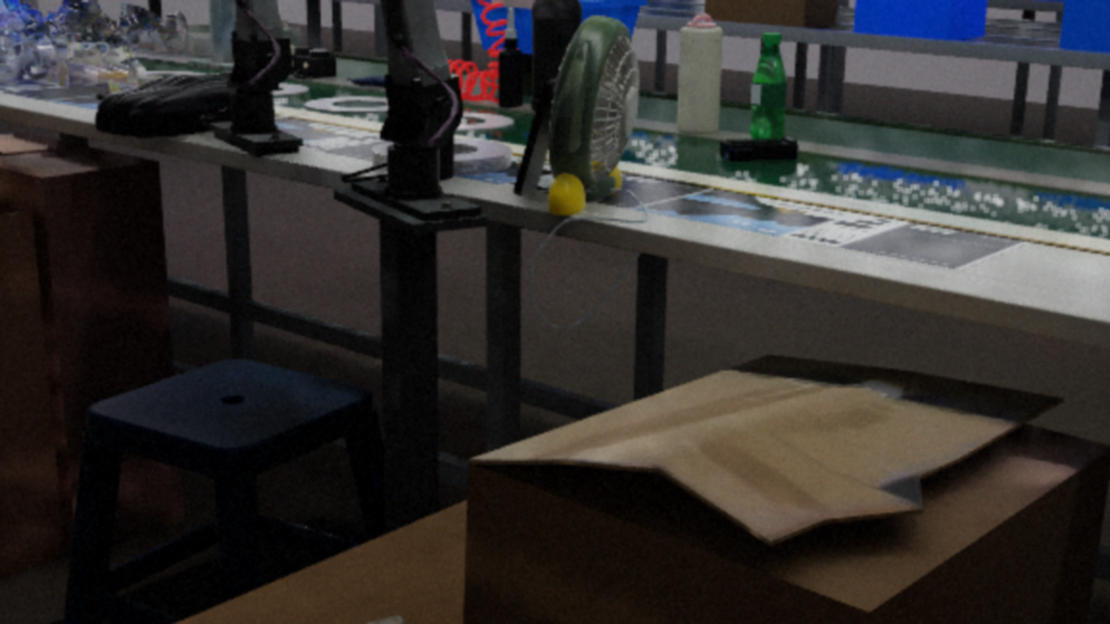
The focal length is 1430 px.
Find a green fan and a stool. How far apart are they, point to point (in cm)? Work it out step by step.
Green fan: pixel (586, 131), depth: about 172.4 cm
Stool: pixel (265, 423), depth: about 185.6 cm
Offset across the image: about 55.2 cm
Depth offset = 185.6 - 172.4 = 13.2 cm
Straight-line distance = sqrt(offset across the image^2 + depth offset^2) = sqrt(55.2^2 + 13.2^2) = 56.8 cm
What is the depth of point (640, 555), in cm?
119.1
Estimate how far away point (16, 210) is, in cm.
230.2
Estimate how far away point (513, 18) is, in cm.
260.4
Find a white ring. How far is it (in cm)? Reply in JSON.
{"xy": [488, 152], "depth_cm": 203.7}
